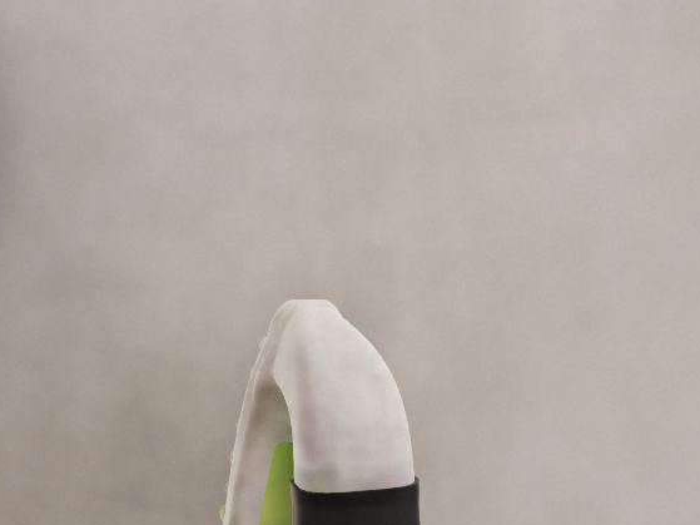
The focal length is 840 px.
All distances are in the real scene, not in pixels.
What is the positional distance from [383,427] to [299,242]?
0.104 metres

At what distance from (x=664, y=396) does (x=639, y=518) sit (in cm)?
3.6

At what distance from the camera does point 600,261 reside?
0.813ft

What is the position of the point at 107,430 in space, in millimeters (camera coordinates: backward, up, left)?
(-219, -44, 63)

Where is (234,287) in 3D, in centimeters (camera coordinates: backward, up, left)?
(-22.7, -0.7, 3.1)

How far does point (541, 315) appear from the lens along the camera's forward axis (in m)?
0.244

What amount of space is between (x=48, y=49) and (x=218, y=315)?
0.274 feet

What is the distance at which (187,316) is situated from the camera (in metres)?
0.224

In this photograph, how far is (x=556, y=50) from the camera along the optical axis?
24.6cm

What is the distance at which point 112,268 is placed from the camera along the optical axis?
22.0 centimetres

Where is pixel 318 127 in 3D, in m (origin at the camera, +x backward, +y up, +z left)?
(-0.232, 0.038, 0.009)

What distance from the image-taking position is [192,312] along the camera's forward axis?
0.224 meters

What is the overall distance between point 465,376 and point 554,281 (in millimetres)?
38

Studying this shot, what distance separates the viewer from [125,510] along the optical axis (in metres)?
0.220

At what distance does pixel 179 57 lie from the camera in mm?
224

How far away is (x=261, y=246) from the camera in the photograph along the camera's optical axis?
0.748ft
